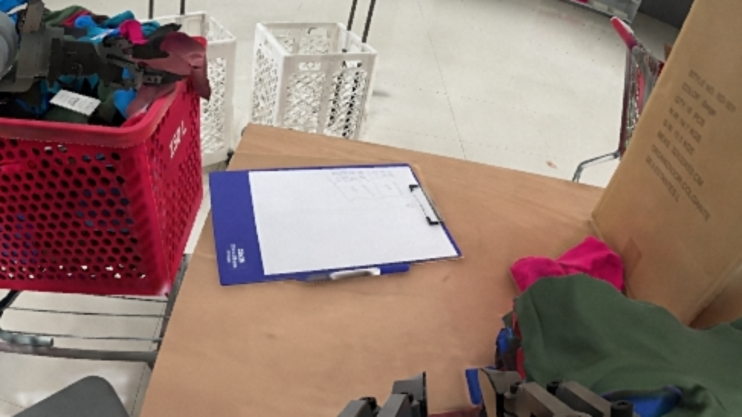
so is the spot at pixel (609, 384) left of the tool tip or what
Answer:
No.
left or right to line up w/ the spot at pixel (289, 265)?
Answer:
Left.
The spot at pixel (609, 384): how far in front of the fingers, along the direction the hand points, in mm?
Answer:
About 116 mm.
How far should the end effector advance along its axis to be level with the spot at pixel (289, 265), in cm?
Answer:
About 37.8 cm.
